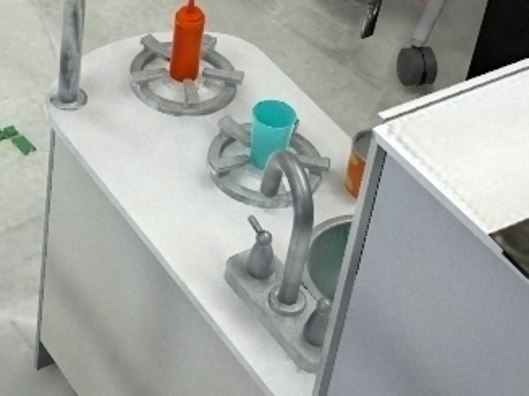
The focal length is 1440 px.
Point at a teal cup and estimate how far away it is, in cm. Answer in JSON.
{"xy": [269, 139], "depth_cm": 157.2}
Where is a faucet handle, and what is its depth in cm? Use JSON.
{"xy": [261, 267], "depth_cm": 145.6}
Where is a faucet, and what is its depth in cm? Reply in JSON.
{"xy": [296, 252], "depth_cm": 139.0}
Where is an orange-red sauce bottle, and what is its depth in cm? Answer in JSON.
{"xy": [188, 65], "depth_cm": 170.1}
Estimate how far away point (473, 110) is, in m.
1.14
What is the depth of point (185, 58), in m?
1.70
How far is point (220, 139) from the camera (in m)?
1.64
